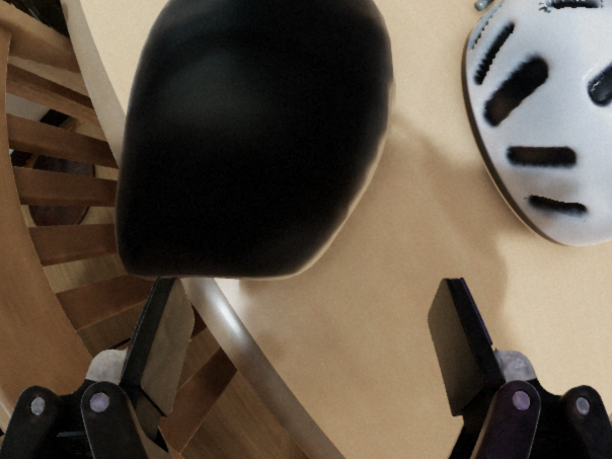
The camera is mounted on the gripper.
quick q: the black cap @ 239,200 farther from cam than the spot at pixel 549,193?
no
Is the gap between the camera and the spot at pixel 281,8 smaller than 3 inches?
no
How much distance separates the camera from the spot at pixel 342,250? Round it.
about 7 inches
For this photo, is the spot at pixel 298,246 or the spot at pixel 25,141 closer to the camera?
the spot at pixel 298,246
